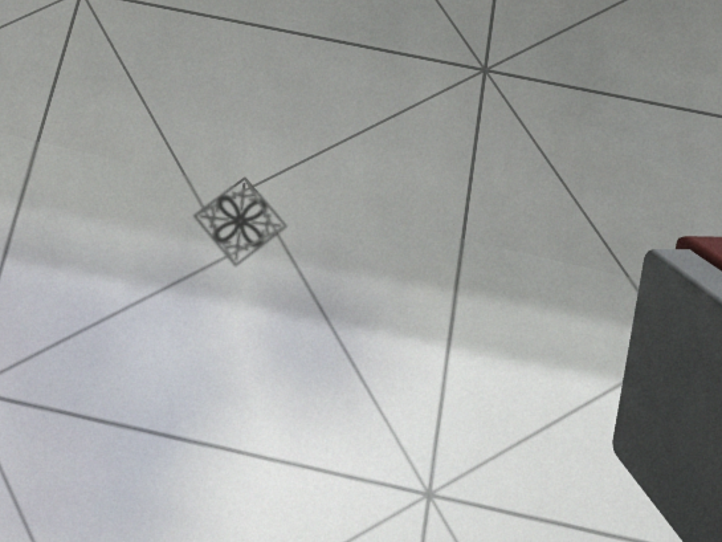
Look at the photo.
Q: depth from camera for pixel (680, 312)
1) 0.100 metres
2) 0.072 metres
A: 2) 0.072 metres
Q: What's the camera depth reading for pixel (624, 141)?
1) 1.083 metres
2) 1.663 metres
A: 1) 1.083 metres
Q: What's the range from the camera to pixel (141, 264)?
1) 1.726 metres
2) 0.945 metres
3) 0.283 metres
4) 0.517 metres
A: 2) 0.945 metres
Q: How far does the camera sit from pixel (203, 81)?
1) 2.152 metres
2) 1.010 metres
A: 2) 1.010 metres
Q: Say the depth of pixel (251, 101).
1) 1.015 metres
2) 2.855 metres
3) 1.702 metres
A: 1) 1.015 metres
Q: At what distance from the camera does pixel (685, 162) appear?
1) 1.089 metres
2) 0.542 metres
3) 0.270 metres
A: 1) 1.089 metres
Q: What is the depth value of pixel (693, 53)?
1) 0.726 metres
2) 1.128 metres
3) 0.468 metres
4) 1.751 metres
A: 2) 1.128 metres
